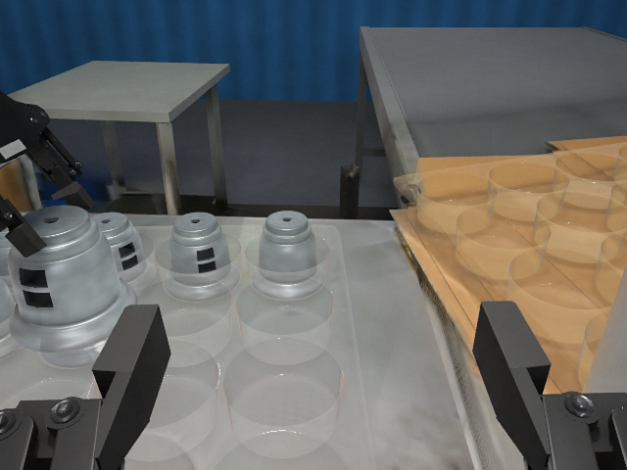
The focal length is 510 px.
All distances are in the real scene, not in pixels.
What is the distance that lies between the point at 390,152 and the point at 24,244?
861mm

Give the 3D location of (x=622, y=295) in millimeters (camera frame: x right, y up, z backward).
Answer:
(136, -26, -224)

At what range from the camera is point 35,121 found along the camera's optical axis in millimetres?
356

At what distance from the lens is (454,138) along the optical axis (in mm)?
1034

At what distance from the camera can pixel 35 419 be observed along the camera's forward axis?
9.0cm

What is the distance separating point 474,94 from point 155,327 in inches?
54.10

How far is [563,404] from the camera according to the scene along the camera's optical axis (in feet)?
0.286

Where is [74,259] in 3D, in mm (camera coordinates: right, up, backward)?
(-163, -17, -350)

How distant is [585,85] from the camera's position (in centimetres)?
142.3

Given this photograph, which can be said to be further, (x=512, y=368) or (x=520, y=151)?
(x=520, y=151)

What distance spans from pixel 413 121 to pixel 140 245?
72.7 centimetres

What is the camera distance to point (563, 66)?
1.660 m

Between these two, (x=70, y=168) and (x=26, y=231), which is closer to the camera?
(x=26, y=231)

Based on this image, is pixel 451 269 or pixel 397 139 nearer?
pixel 451 269

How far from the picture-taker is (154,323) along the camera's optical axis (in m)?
0.108

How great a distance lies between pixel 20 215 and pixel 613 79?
1.632m

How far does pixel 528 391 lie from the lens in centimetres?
9.0
